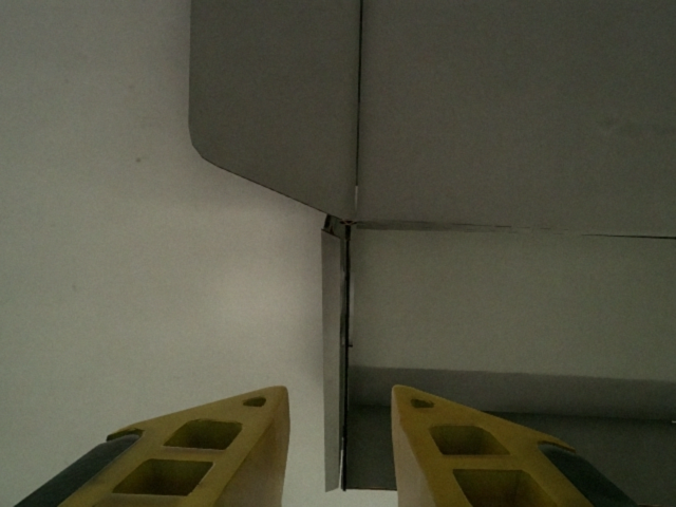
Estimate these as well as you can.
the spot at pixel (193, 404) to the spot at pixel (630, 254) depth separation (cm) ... 4.6
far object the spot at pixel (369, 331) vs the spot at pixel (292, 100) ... spot at pixel (369, 331)
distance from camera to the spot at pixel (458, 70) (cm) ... 8.9
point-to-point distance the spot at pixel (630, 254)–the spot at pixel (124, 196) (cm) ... 18.1
